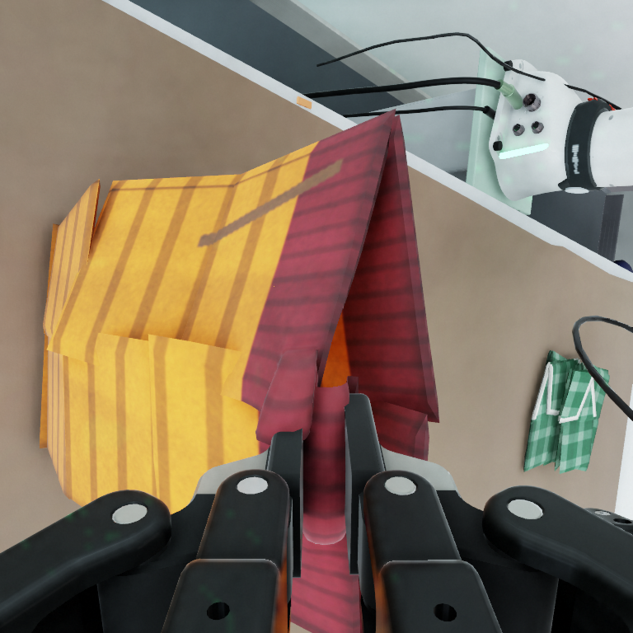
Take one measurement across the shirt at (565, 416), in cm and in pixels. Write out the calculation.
Actual size: about 17.0 cm
Opposite edges: (554, 463), (579, 359)
Size in pixels = sqrt((579 - 554)^2 + (463 - 359)^2) = 107 px
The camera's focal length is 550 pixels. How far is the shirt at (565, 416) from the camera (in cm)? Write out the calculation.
Distance from the camera = focal length * actual size / size in pixels = 550 * 17.0 / 107 = 87.4 cm
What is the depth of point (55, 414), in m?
0.281
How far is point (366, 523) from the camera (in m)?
0.085
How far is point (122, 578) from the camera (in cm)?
8.0
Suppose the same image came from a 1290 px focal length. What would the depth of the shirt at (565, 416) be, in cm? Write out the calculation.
Distance from the camera = focal length * actual size / size in pixels = 1290 * 17.0 / 107 = 205.0 cm
